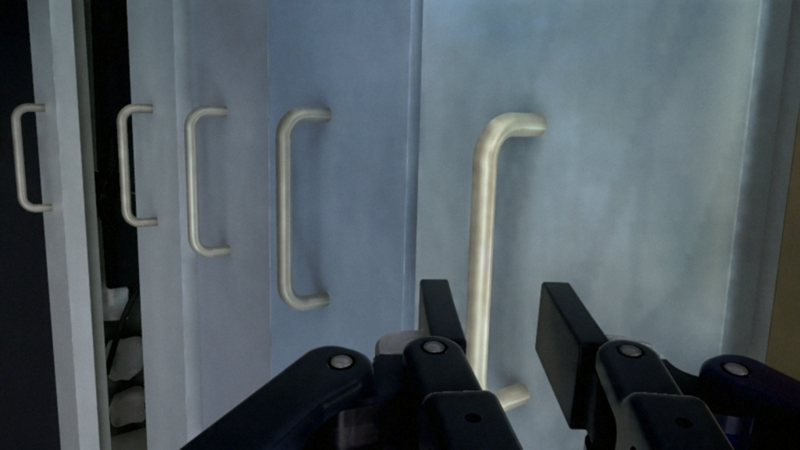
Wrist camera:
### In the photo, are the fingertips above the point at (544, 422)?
Yes.

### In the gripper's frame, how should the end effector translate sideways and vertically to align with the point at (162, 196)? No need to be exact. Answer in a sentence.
The in-plane displacement from the gripper axis to the point at (162, 196) amounts to 0.23 m left and 0.06 m down.

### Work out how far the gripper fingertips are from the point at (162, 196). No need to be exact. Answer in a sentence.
The distance separating the point at (162, 196) from the fingertips is 0.44 m.

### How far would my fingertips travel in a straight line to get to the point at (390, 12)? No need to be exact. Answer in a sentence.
Distance from the claw tips to the point at (390, 12) is estimated at 0.16 m.

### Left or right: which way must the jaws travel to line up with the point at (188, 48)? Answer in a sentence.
From the hand's current position, the point at (188, 48) is to the left.

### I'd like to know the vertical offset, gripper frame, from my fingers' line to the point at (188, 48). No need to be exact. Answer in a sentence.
To line the gripper up with the point at (188, 48) in its own frame, it must move 0.06 m up.

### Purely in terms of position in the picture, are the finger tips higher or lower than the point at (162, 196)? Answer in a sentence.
In the picture, the finger tips appear lower than the point at (162, 196).

